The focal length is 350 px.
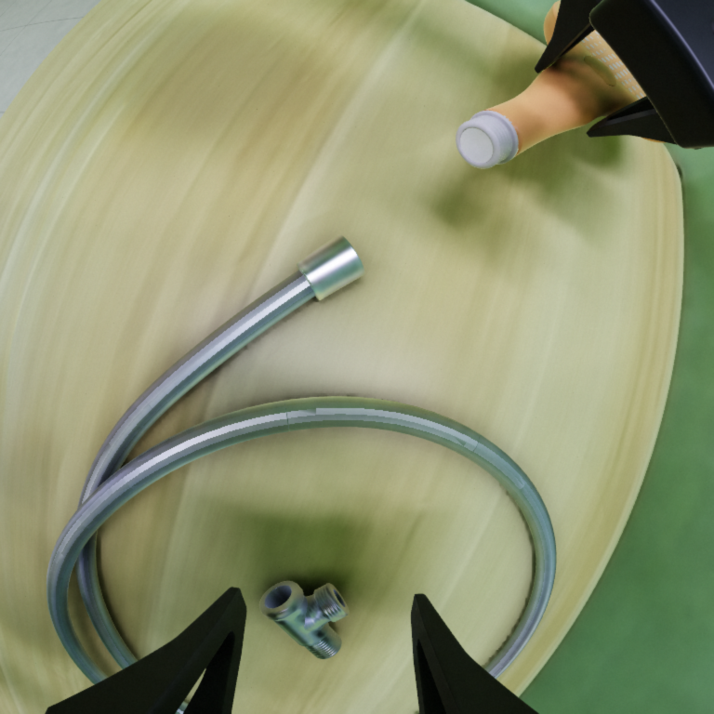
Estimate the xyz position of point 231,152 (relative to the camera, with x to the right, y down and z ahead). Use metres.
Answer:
(-0.071, -0.115, 0.168)

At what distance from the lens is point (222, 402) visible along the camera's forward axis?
0.550 ft

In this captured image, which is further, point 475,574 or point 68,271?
point 475,574

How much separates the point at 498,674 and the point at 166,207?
39.1 centimetres

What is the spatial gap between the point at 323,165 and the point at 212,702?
238mm

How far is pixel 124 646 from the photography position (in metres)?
0.144

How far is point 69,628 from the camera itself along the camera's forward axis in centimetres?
12.4

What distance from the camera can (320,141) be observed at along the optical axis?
0.578 ft

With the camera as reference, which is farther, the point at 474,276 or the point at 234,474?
the point at 474,276

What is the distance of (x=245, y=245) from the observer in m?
0.170

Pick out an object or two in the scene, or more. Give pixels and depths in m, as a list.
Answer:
- silver metal shower hose (376, 414): 0.164 m
- metal coupling nut (327, 258): 0.153 m
- silver angle valve fitting (297, 620): 0.149 m

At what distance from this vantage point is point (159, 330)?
0.533 ft

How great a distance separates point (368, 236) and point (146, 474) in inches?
6.39

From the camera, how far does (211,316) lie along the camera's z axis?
16.7 cm

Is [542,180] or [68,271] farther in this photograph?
[542,180]

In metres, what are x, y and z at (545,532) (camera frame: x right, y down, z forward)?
(0.118, 0.110, 0.181)

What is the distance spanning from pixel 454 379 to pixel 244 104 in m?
0.205

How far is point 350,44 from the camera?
179 millimetres
